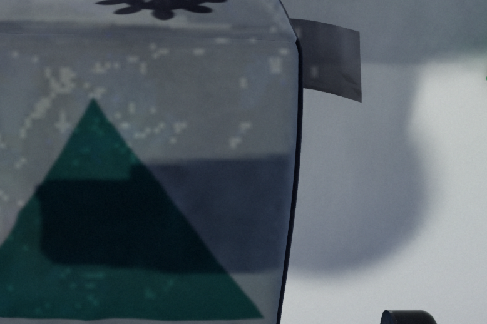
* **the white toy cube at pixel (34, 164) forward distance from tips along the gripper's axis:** 1.9 cm
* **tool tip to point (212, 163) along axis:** 1.9 cm
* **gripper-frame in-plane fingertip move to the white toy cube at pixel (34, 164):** left 1.7 cm; up 1.5 cm
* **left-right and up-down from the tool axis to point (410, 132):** right 13.6 cm; down 7.6 cm
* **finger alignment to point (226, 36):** right 2.0 cm; up 4.0 cm
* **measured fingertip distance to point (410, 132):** 26.1 cm
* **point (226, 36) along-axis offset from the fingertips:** 2.3 cm
